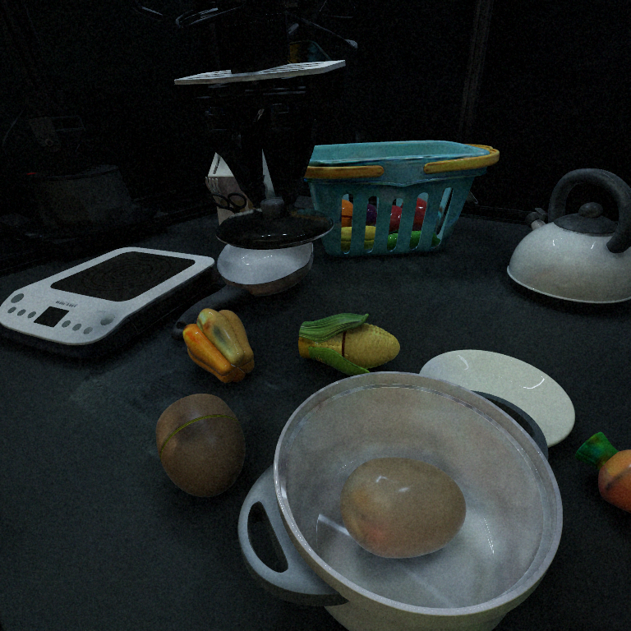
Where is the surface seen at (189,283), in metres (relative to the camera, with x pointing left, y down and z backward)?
(0.137, -0.034, -0.407)

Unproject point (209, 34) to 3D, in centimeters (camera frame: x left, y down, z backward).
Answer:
(23.5, -61.9, -82.7)

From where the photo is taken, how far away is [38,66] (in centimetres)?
52.0

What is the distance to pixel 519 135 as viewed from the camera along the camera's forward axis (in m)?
0.598

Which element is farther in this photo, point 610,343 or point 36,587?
point 610,343

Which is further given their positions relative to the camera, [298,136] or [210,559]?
[298,136]

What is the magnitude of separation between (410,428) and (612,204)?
0.571 m

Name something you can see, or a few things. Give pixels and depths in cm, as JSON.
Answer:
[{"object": "brown toy food", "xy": [191, 449], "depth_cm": 19.4}, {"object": "kettle", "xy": [555, 280], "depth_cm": 37.2}, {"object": "smoked lid", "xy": [284, 227], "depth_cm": 34.7}, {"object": "teal basket", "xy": [426, 175], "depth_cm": 43.9}, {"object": "toy corn", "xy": [342, 361], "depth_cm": 28.4}, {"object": "brown round food", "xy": [409, 495], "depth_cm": 16.3}]

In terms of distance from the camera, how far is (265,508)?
0.155 m

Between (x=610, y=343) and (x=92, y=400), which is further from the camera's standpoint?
(x=610, y=343)

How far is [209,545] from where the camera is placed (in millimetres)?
191

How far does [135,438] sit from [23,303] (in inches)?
8.74

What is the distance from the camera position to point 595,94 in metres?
0.527

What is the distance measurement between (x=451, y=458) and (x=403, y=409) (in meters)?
0.039

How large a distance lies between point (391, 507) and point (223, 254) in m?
0.371

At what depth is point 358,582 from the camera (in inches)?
6.74

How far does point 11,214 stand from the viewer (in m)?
0.682

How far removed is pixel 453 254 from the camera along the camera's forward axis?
1.718 ft
